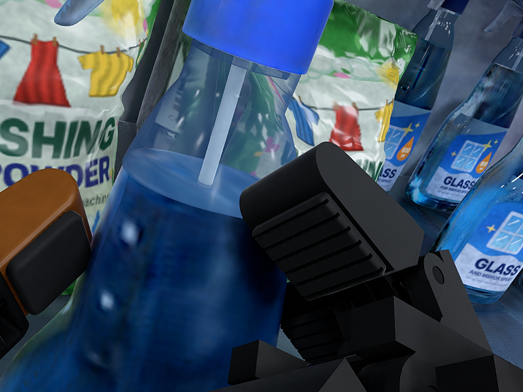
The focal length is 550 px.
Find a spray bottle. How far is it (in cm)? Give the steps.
Pixel: (459, 172)
Opposite edges: (453, 110), (502, 139)
Apparent size = sqrt((502 - 453)**2 + (139 - 110)**2) = 57 px
Real size ~ 7.3 cm
Distance = focal length * real size / apparent size = 550 * 7.3 / 57 = 70.4 cm
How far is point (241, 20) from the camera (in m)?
0.11
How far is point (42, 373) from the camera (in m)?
0.15
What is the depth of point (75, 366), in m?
0.14
